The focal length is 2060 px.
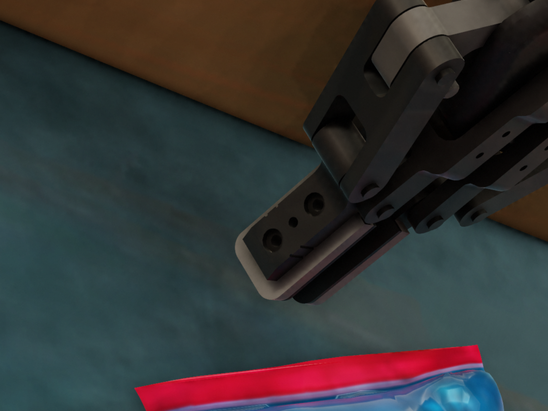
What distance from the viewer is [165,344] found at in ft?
1.933

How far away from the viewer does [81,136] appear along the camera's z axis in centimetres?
61.9

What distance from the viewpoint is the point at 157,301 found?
0.597 meters

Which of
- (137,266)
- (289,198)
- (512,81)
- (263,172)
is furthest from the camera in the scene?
(263,172)

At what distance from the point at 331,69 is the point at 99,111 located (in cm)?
7.4

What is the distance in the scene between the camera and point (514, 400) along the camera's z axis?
665mm

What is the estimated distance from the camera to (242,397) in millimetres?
560

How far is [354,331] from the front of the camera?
639 millimetres

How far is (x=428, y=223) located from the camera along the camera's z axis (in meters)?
0.572

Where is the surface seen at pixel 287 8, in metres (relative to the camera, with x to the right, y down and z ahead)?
(0.004, -0.059, 0.623)

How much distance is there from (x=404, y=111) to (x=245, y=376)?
0.100 metres

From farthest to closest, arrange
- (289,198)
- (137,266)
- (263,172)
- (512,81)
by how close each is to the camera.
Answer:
(263,172)
(137,266)
(289,198)
(512,81)

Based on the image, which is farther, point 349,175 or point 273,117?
point 273,117

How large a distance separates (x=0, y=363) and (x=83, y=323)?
1.33 inches

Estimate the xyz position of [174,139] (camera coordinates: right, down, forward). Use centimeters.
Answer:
(-3.1, -2.0, 64.3)

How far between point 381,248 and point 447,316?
0.102 meters

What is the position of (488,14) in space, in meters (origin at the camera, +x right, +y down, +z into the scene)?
(0.053, -0.047, 0.507)

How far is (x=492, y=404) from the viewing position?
1.959ft

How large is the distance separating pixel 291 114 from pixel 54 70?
0.081 meters

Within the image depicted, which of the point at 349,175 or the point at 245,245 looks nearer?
the point at 349,175

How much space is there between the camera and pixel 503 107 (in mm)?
529

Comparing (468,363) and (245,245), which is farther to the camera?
(468,363)

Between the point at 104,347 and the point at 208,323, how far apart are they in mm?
41
